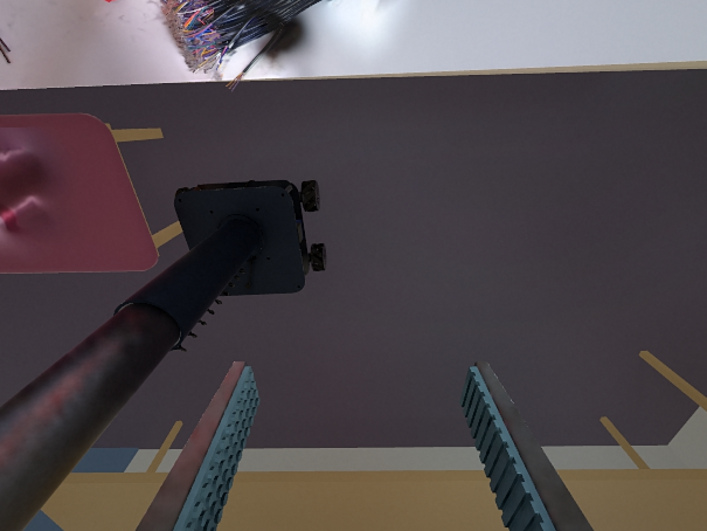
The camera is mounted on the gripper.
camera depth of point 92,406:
45 cm
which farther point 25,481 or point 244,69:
point 244,69
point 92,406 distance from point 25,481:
10 cm
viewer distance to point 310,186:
120 cm
